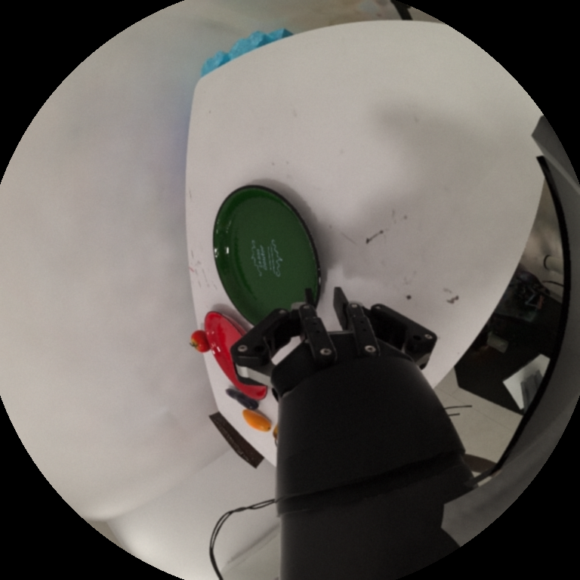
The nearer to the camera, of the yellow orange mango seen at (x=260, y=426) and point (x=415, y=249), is point (x=415, y=249).
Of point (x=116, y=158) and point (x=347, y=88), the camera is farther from point (x=116, y=158).
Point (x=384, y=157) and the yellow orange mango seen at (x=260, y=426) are 66.6 centimetres apart.
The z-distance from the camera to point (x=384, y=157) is 16.1 centimetres.
